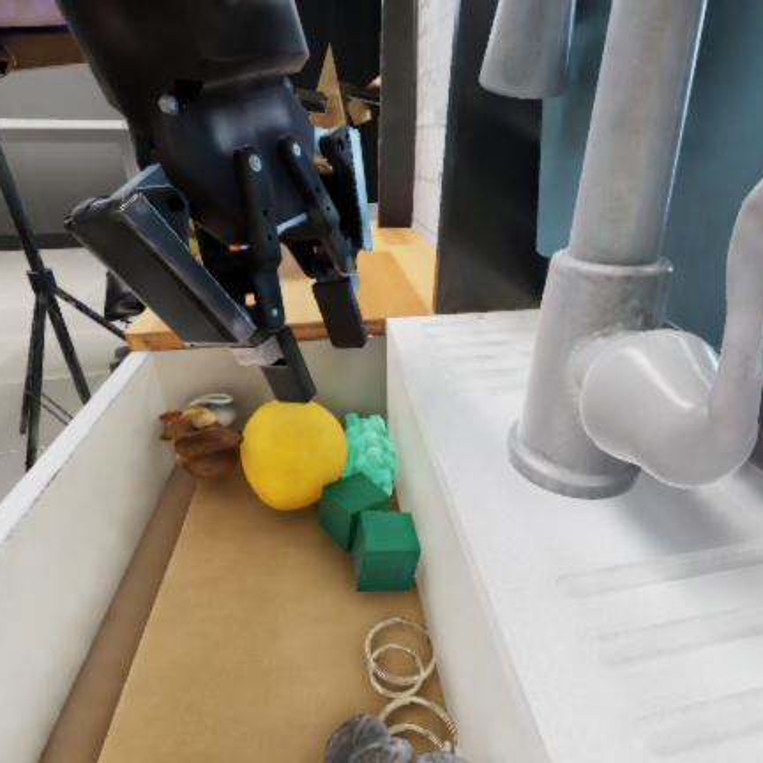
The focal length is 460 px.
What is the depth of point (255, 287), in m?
0.18
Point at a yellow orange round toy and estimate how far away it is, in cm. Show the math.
Position in the image: (271, 463)
Opposite edges: (240, 455), (345, 455)
Apparent span = 345 - 240 = 105 px
Real span ≈ 6.0 cm
Depth = focal length * real span / apparent span = 460 * 6.0 / 105 = 26.3 cm
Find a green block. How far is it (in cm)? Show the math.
Position in the image: (347, 490)
Opposite edges: (324, 531), (371, 480)
Apparent span = sqrt((371 - 324)^2 + (531 - 480)^2) = 69 px
Real span ≈ 4.0 cm
Depth = focal length * real span / apparent span = 460 * 4.0 / 69 = 26.7 cm
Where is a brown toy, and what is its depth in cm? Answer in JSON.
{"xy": [193, 421], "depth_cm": 27.7}
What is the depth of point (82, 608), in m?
0.20
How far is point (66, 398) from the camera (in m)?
1.35
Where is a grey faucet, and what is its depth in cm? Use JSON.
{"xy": [573, 423], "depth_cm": 15.1}
